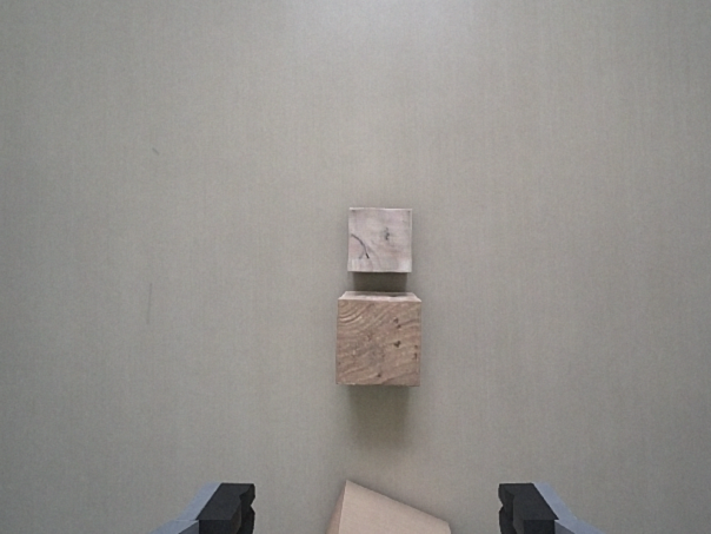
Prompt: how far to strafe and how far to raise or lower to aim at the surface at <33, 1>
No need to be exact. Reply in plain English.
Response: The offset is 27 cm left and 28 cm up.

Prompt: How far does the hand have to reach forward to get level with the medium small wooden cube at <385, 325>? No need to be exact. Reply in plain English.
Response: Something like 8 cm.

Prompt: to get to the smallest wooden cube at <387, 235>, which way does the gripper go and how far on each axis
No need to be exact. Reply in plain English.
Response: Travel 1 cm right, 9 cm up and 9 cm forward.

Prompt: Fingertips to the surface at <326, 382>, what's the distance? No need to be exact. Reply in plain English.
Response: Roughly 14 cm.

